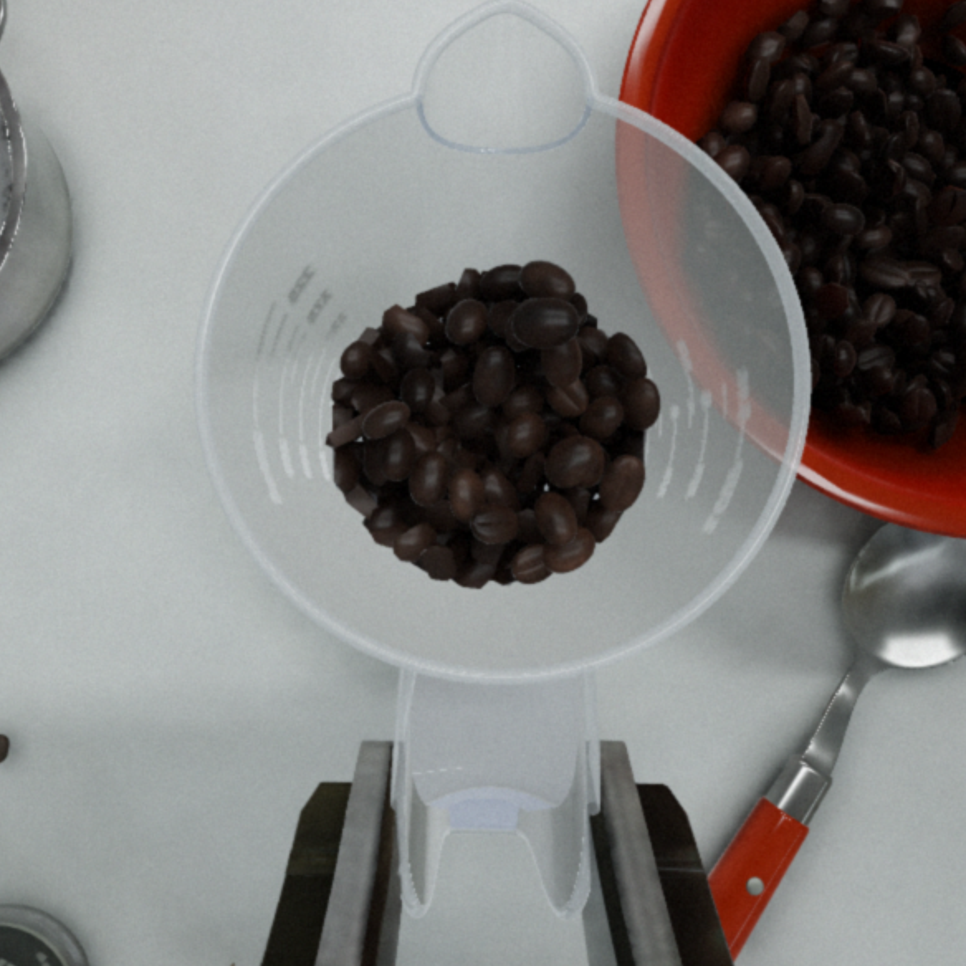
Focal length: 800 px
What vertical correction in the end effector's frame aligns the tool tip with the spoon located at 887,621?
down 3.1cm

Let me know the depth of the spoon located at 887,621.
approx. 21.8cm

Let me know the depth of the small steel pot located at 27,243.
approx. 19.6cm

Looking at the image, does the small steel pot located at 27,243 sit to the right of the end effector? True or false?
false

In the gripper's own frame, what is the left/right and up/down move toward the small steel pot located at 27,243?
left 11.1cm and up 6.6cm

